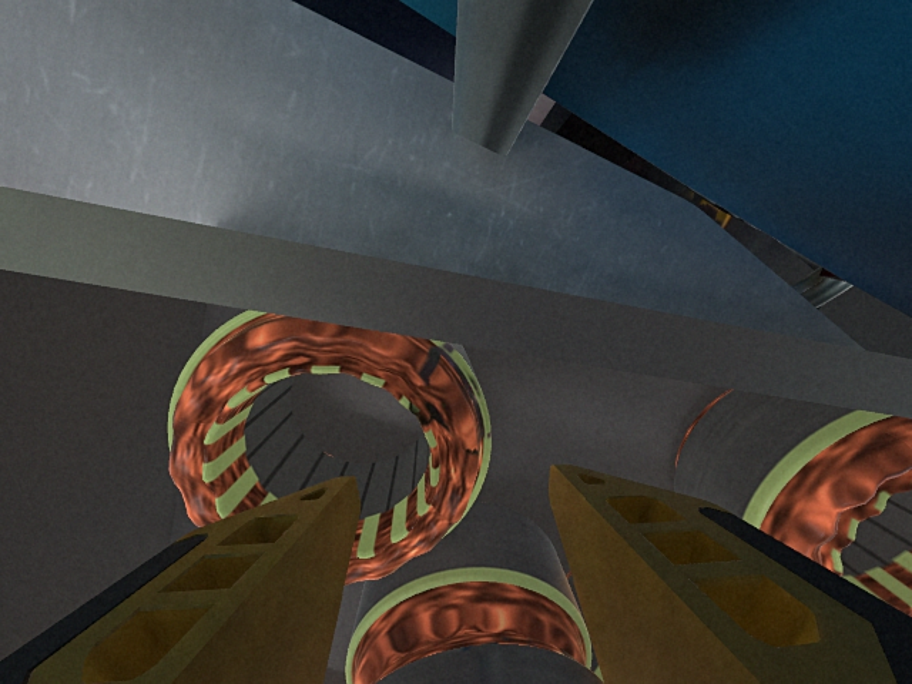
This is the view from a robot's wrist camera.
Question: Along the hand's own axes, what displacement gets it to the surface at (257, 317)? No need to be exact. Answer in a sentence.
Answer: It's 0.06 metres to the left, 0.05 metres up and 0.02 metres forward.

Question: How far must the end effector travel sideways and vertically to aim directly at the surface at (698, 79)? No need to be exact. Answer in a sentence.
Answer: Translate 0.08 metres to the right and 0.12 metres up.

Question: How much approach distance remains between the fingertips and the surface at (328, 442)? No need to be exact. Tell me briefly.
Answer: Approx. 0.06 metres.

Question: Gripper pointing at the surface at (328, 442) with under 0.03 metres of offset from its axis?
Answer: no

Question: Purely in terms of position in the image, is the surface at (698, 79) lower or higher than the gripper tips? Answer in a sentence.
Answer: The surface at (698, 79) is higher in the image.

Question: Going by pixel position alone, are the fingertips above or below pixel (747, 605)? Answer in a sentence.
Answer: In the frame, the fingertips are above pixel (747, 605).

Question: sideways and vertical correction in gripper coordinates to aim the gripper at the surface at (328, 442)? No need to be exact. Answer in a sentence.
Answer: The sideways and vertical offset from the gripper's axis to the surface at (328, 442) is 0.06 metres to the left and 0.03 metres down.

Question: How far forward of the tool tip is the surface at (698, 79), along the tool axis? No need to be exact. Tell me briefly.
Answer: Looks like 0.04 metres.

